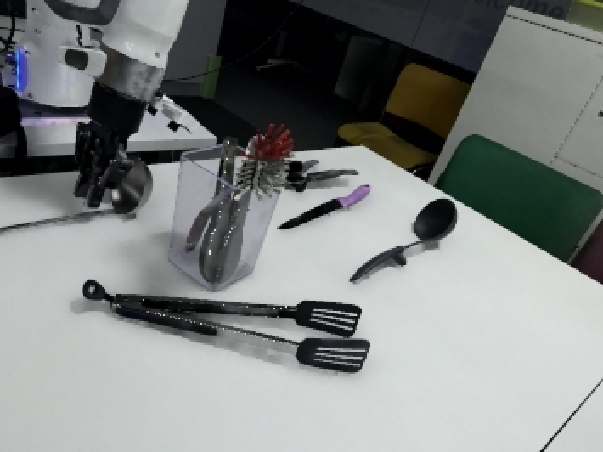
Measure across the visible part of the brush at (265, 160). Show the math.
True span ~ 8.1 cm
Endpoints: (261, 200), (269, 126)
Apparent span = sqrt((269 - 261)**2 + (200 - 126)**2) = 74 px
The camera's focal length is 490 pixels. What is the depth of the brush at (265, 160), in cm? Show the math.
Depth = focal length * true span / apparent span = 490 * 8.1 / 74 = 53.6 cm
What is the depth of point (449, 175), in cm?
170.1
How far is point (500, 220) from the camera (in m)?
1.647
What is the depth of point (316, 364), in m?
0.579
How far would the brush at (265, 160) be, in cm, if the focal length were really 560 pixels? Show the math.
Depth = focal length * true span / apparent span = 560 * 8.1 / 74 = 61.3 cm
